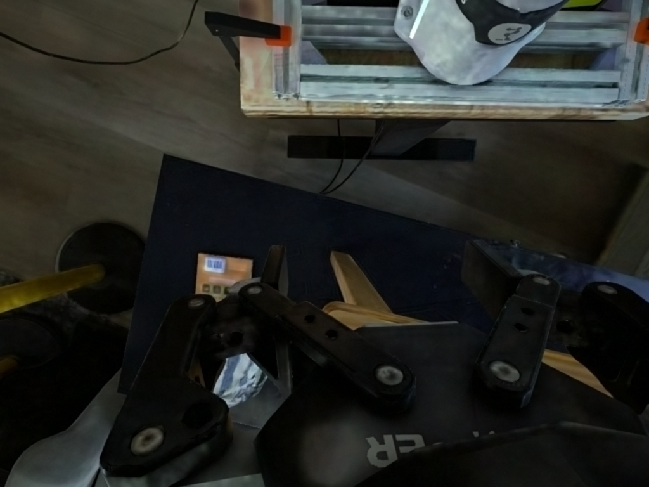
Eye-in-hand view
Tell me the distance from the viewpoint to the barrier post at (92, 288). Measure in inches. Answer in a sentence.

The barrier post at (92, 288) sits about 46.7 inches away.

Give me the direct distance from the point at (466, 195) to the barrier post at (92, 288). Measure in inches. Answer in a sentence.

The distance is about 54.1 inches.

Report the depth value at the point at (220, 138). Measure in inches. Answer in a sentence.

Its depth is about 45.5 inches.

